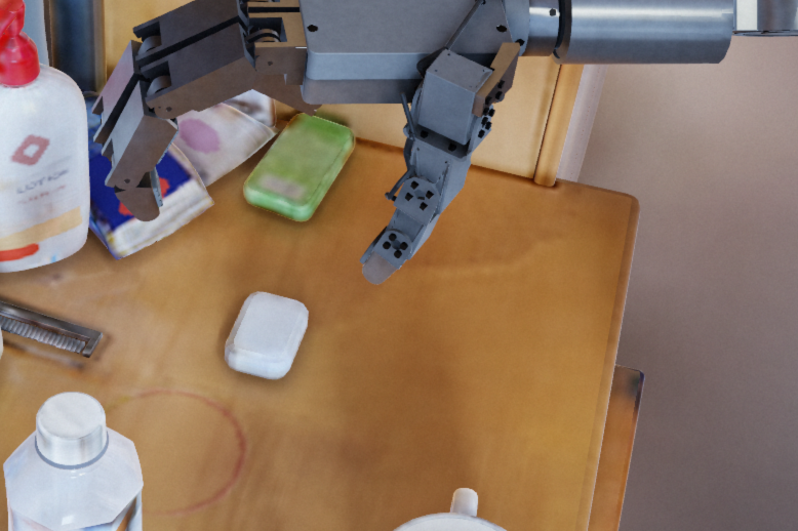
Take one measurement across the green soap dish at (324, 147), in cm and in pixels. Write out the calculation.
Actual span ≈ 4.9 cm
Opposite edges: (270, 147), (330, 185)
Apparent span = √((330 - 270)² + (185 - 147)²) = 71 px
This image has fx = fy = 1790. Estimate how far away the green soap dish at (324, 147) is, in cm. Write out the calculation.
Depth = focal length · actual span / apparent span = 1790 · 4.9 / 71 = 123.5 cm
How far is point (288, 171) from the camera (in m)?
1.191
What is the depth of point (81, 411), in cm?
78.6
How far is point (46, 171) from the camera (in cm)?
106.0
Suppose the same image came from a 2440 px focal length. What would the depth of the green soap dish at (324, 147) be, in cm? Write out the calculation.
Depth = focal length · actual span / apparent span = 2440 · 4.9 / 71 = 168.4 cm
